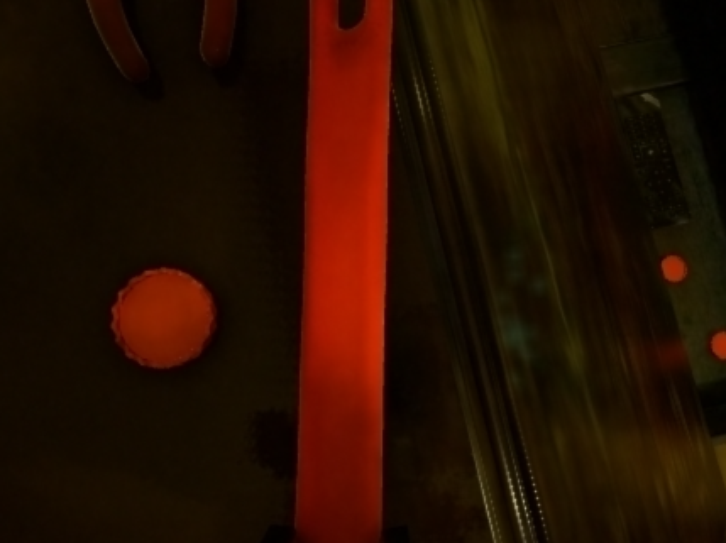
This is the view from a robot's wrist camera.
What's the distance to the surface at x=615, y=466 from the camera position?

That's 183 millimetres.

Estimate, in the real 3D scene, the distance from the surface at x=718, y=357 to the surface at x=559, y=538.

Roughly 498 millimetres in a straight line.

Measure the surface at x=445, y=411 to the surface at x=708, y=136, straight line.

Around 613 millimetres.

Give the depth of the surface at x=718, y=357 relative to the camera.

Its depth is about 482 millimetres.

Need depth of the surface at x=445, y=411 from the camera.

Around 134 millimetres.

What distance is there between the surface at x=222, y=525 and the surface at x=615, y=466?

Close to 170 millimetres.

